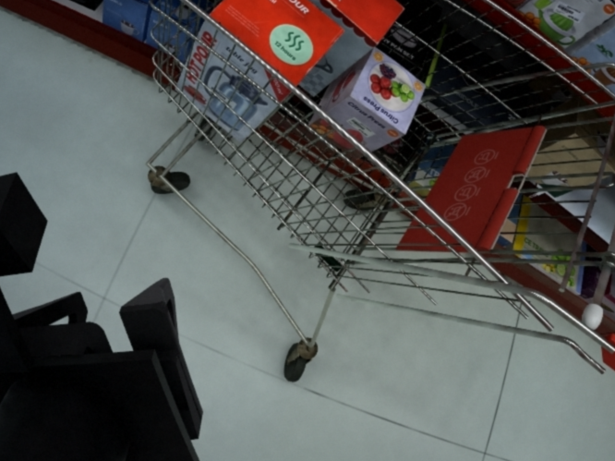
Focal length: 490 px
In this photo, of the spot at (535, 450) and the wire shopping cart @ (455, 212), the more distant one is the spot at (535, 450).
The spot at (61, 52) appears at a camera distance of 120 cm.
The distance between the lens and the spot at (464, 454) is 134 cm.
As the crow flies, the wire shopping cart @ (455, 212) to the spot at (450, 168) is 12 cm.
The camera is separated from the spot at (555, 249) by 147 cm.
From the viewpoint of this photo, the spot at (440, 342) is 141 cm away.
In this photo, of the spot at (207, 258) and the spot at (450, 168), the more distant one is the spot at (207, 258).
